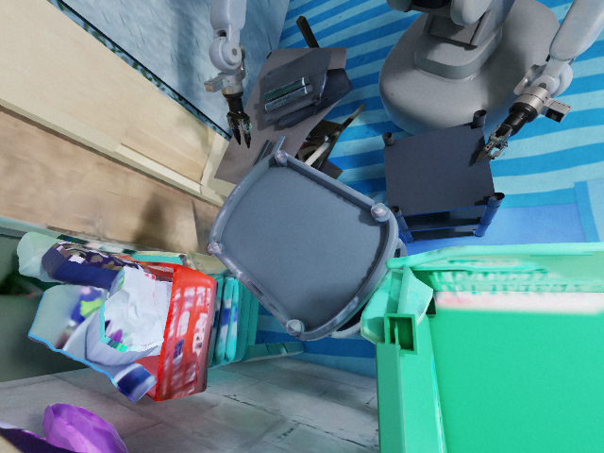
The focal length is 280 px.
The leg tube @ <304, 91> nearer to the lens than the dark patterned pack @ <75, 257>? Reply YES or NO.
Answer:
NO
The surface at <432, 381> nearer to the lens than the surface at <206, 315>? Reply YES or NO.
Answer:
YES
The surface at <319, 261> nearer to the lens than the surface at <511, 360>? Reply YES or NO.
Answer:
NO
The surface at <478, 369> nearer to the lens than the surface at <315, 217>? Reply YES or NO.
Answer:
YES
